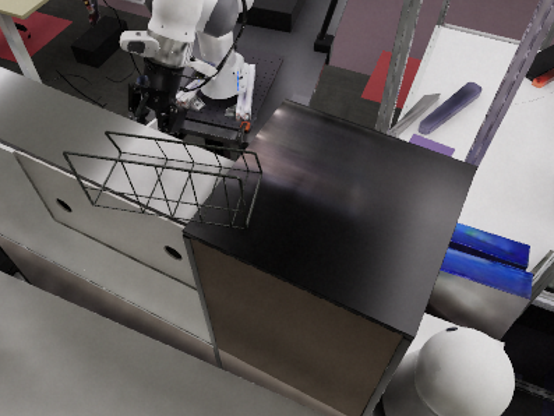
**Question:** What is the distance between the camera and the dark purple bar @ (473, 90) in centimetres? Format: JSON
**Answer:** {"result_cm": 230.2}

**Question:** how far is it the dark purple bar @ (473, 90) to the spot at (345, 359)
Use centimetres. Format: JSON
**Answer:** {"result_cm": 199.5}

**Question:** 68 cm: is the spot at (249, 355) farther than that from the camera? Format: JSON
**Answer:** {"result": true}

